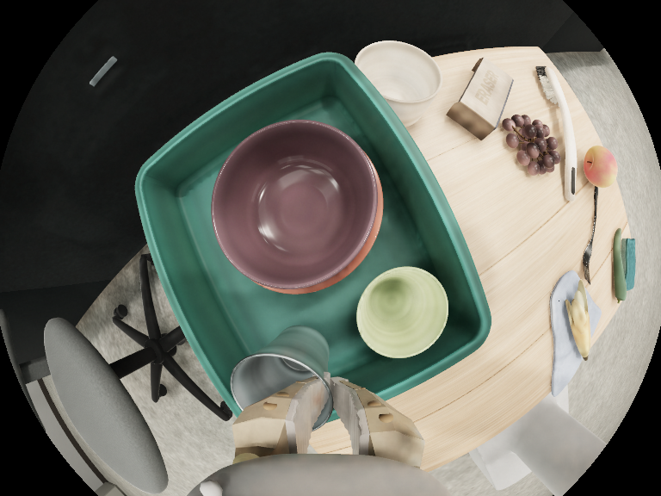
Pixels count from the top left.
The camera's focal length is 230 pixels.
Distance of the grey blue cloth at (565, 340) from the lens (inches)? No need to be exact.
9 inches
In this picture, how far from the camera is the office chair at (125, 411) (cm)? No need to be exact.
22 centimetres
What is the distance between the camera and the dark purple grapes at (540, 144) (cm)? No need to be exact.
20 centimetres
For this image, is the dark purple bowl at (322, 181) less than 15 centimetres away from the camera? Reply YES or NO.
NO
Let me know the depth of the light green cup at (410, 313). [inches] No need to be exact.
9 inches
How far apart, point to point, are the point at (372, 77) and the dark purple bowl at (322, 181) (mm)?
165 millimetres
